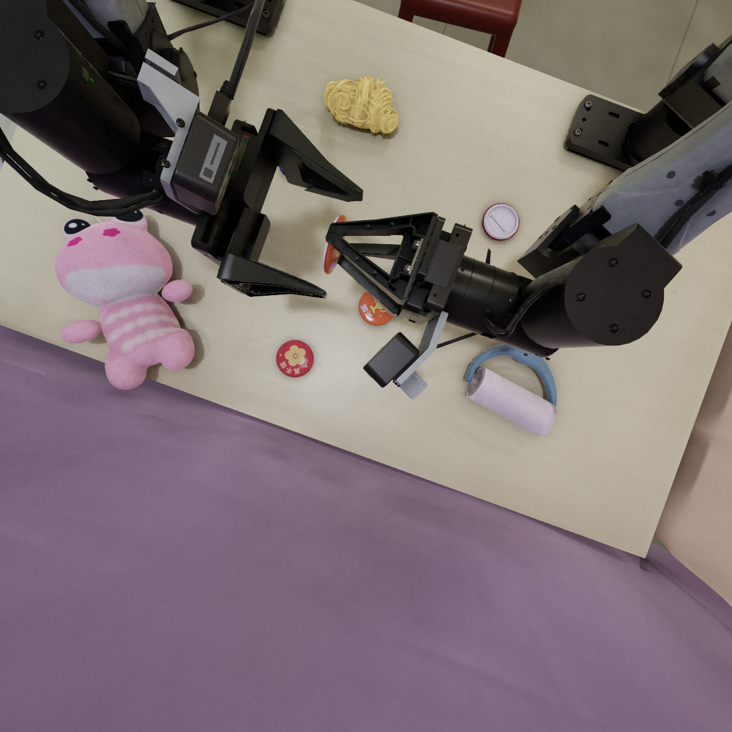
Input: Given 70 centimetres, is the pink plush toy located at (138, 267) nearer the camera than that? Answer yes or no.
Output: Yes.
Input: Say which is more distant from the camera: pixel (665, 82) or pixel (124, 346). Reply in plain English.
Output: Looks like pixel (665, 82).
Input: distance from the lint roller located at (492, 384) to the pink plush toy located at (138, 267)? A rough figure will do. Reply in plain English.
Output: They're about 45 centimetres apart.
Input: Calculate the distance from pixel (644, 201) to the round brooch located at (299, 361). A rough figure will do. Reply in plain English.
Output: I get 37 centimetres.
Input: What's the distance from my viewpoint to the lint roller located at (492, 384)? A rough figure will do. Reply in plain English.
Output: It's about 41 centimetres away.
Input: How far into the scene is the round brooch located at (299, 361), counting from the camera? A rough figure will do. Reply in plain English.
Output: It's 45 centimetres away.
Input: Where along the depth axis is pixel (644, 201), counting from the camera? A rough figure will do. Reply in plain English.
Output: I'd say 22 centimetres.
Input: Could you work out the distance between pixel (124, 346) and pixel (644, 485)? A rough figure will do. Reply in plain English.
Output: Straight line: 70 centimetres.
